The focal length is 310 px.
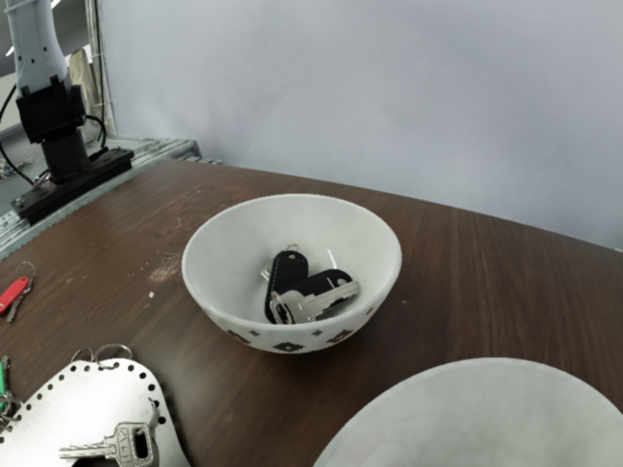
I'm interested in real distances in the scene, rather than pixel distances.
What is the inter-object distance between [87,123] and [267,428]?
729 mm

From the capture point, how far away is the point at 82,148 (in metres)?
0.326

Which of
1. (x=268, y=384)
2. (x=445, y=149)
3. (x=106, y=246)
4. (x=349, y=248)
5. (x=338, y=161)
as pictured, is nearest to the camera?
(x=268, y=384)

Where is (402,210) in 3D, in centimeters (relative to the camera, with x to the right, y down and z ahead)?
(8.7, -2.2, 28.4)

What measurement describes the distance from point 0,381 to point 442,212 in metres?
0.384

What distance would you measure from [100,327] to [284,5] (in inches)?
15.87

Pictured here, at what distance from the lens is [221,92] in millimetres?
432

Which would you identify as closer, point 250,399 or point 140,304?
point 250,399

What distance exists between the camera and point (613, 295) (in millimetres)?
169

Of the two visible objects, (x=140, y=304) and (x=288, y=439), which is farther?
(x=140, y=304)

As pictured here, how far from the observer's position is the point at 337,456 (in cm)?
6.5

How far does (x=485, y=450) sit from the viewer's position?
0.086 m

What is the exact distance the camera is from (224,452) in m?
0.108

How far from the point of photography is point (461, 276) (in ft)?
0.668

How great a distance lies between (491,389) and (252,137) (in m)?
0.446

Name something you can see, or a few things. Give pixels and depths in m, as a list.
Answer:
- grey key holder plate (91, 426): 0.101 m

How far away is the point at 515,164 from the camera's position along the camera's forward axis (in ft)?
1.009

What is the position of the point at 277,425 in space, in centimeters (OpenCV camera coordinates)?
(-1.5, 8.7, 12.2)
